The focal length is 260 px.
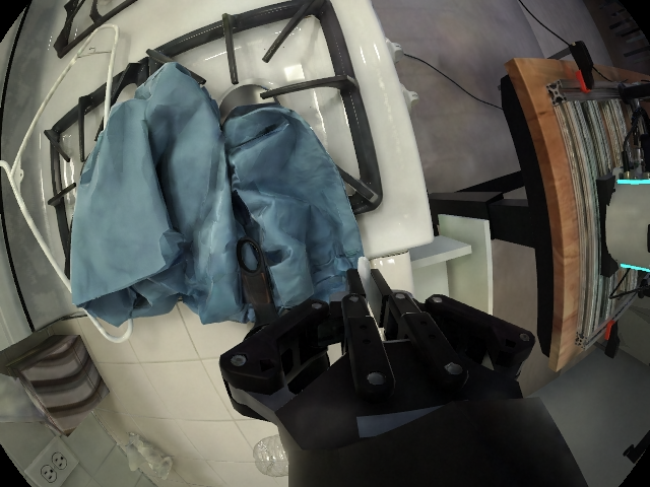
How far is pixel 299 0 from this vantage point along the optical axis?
0.674ft

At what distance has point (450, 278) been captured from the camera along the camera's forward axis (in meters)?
0.46

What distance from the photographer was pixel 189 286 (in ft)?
0.71

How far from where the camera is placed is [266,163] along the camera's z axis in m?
0.21

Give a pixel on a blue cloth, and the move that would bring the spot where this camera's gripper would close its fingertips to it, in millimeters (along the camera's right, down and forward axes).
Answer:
[159, 246], offset (-151, -23, 5)

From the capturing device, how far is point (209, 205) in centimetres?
19.3

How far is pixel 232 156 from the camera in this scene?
186mm

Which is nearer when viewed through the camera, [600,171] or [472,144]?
[600,171]

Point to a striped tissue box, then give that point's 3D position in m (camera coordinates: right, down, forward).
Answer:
(64, 384), at (-0.378, 0.204, 0.206)

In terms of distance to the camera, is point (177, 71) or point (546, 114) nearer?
point (177, 71)

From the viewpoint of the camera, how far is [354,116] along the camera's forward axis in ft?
0.77

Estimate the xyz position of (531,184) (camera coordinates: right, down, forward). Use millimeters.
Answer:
(365, -105, 357)

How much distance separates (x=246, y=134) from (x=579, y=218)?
507 mm

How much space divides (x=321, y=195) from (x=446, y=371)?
0.20m

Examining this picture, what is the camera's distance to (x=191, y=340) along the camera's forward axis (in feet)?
0.90

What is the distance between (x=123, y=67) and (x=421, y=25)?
1.45 meters

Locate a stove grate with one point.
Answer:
(341, 57)

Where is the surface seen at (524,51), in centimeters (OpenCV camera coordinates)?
(127.8, -123.2, 101.0)

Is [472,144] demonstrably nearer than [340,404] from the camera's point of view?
No

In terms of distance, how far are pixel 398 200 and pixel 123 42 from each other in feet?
1.43

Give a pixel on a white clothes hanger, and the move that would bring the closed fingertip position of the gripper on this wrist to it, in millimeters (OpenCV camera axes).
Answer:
[57,269], offset (-310, 2, 6)
